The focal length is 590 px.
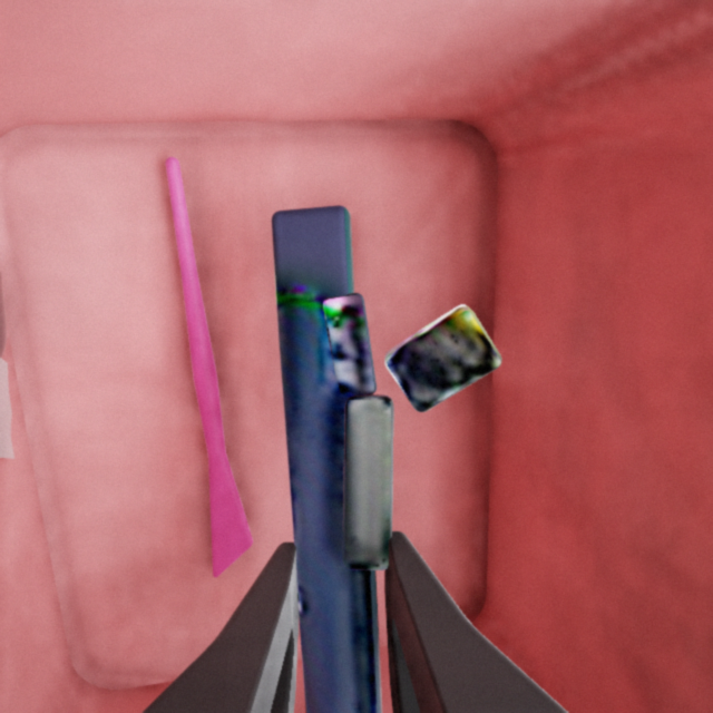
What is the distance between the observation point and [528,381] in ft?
0.454

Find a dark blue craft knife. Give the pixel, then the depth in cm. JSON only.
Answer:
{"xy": [312, 308], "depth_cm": 10.3}

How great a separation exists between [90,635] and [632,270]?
0.512 ft

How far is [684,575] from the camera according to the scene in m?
0.099

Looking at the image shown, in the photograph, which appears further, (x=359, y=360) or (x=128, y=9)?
(x=359, y=360)

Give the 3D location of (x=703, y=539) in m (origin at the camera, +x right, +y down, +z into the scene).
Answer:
(0.056, 0.029, 0.094)

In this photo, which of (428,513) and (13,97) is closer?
(13,97)

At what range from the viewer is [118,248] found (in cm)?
13.2

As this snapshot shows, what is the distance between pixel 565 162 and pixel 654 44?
3.4 cm

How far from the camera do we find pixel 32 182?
4.95 inches

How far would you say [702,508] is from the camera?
0.094 metres

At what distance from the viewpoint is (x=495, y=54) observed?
95mm

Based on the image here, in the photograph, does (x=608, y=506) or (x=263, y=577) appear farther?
(x=608, y=506)

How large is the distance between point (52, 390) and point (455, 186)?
0.107m

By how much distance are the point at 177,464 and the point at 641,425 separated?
10.6 cm

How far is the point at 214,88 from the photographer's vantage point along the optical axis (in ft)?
0.343

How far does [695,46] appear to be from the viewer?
80 millimetres

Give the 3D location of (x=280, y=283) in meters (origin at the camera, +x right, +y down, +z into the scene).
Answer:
(-0.013, -0.013, 0.104)
